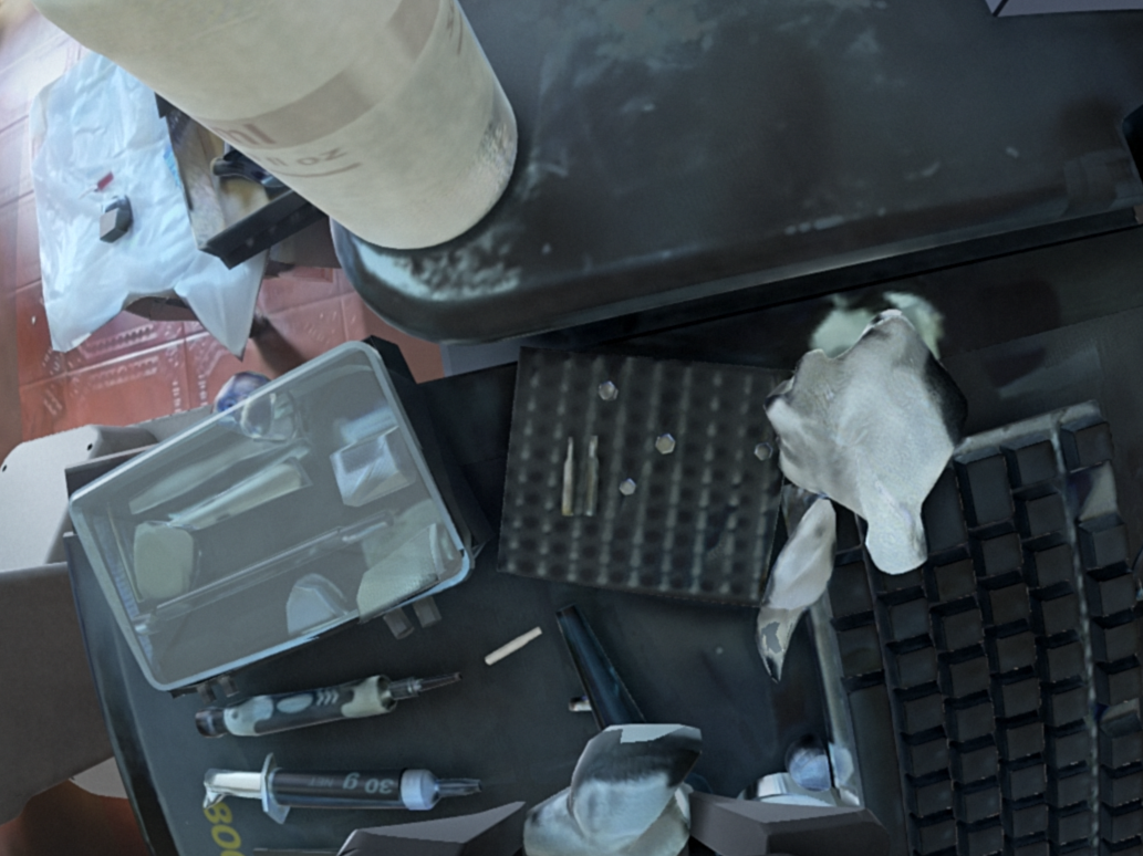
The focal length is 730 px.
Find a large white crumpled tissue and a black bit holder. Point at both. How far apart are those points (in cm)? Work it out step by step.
Large white crumpled tissue: pixel (902, 419), depth ≈ 22.4 cm
Black bit holder: pixel (682, 505), depth ≈ 25.6 cm
Gap in the image plane ≈ 7.7 cm
Depth gap = 25.6 − 22.4 = 3.2 cm
Distance = √(gap in the image plane² + depth gap²) = √(7.7² + 3.2²) = 8.3 cm
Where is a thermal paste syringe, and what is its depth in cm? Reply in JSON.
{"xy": [328, 782], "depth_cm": 26.0}
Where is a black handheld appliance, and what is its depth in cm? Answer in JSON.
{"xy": [571, 622], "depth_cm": 25.6}
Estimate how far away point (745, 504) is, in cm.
25.5
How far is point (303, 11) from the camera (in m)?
0.107
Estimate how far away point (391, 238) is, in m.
0.216
